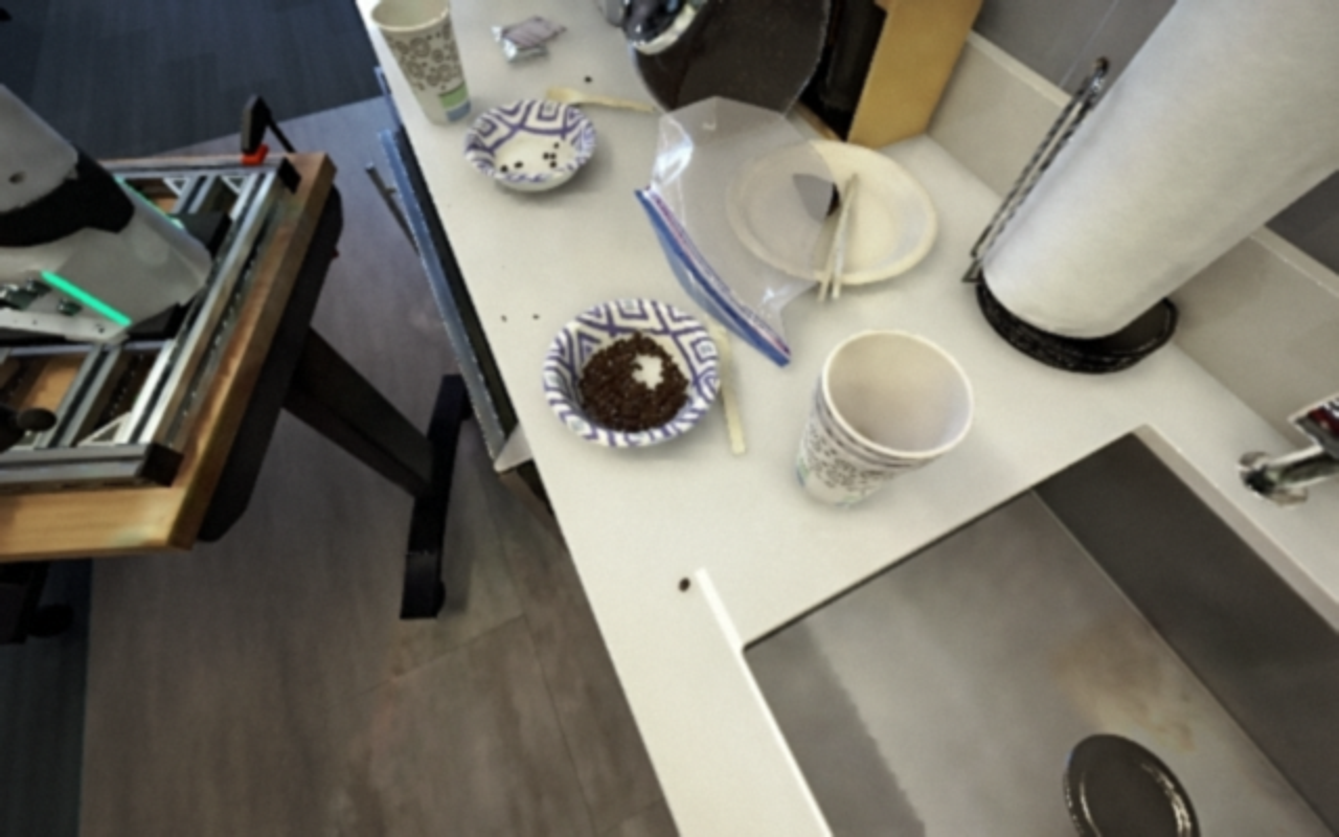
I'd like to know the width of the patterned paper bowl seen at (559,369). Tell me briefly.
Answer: I'd estimate 5.9 inches.
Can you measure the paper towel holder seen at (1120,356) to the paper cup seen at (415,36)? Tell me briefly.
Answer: About 30.6 inches, straight-line.
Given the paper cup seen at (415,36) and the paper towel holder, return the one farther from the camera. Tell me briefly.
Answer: The paper cup is the more distant one.
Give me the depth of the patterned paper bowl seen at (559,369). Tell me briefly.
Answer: I'd estimate 16.8 inches.
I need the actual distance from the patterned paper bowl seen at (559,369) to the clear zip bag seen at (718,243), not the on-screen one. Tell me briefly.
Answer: My estimate is 7.6 inches.
